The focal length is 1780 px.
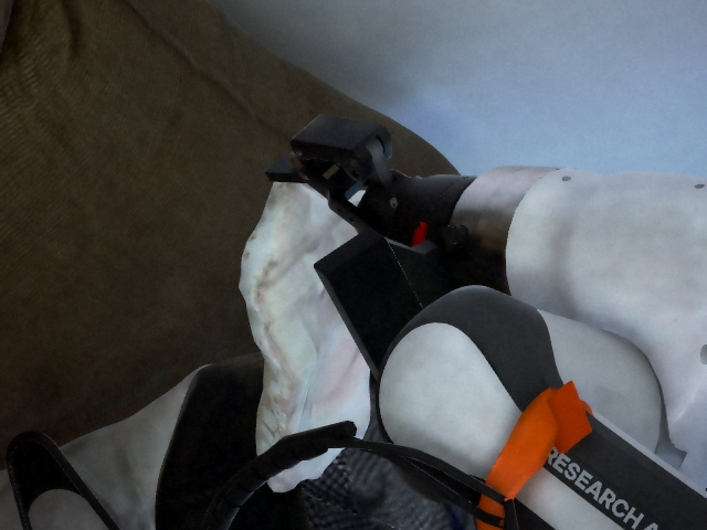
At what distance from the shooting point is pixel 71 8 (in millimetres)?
1217

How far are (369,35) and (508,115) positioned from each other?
294mm

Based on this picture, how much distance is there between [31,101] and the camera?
1.21 meters

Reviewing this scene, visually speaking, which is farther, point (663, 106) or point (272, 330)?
point (663, 106)

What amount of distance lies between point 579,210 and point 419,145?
0.80 meters

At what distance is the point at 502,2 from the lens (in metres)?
1.74

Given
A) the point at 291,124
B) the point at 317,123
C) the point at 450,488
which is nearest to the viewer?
the point at 450,488

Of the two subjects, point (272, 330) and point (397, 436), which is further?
point (272, 330)

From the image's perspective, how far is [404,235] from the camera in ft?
3.16

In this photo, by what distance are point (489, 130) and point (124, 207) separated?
825 millimetres

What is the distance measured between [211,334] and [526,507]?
28.66 inches

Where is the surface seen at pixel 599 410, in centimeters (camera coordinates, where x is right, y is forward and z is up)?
(11.1, 80.0, -6.5)

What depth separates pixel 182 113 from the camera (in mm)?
1317

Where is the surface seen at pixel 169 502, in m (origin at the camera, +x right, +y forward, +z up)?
(-0.125, 1.208, -0.162)

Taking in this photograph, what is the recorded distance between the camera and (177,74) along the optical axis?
1.31 m

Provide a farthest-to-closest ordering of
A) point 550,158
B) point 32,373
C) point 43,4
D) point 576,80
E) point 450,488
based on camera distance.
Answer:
point 550,158 → point 576,80 → point 32,373 → point 43,4 → point 450,488

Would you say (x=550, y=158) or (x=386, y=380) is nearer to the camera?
(x=386, y=380)

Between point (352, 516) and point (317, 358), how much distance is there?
40.2 cm

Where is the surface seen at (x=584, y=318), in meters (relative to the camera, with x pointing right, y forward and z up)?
(0.113, 0.866, -0.026)

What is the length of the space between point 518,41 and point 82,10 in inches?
27.61

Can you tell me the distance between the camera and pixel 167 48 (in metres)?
1.30

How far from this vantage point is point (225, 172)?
4.497 feet

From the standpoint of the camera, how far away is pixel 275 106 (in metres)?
1.45
